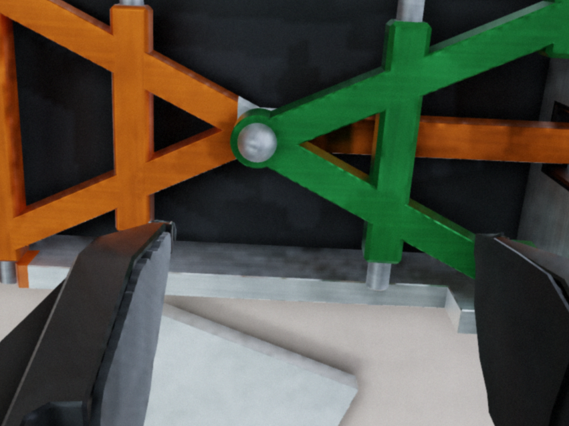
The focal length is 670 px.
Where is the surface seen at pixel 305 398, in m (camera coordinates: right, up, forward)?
(0.006, -0.053, 0.193)

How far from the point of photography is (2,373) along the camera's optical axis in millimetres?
74

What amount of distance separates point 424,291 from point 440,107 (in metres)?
0.045

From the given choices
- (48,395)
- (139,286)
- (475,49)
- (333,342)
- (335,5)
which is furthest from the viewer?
(333,342)

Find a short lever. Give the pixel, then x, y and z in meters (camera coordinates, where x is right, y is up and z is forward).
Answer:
(380,95), at (0.019, 0.023, 0.132)

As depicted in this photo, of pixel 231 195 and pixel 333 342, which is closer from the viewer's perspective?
pixel 231 195

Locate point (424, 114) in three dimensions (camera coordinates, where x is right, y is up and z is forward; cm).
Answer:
(3.4, 2.4, 16.5)

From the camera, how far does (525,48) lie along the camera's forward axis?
128 millimetres

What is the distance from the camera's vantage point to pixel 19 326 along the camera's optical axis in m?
0.081

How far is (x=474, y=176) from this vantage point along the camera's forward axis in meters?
0.170

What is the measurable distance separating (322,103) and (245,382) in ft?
0.304

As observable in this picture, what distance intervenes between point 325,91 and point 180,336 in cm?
8.5

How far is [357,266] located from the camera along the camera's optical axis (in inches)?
6.54

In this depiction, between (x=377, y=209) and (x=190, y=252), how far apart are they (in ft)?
0.172

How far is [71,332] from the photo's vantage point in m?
0.072

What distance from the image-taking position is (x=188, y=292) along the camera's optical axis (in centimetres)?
15.8

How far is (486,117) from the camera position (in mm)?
165

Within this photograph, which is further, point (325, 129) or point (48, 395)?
point (325, 129)
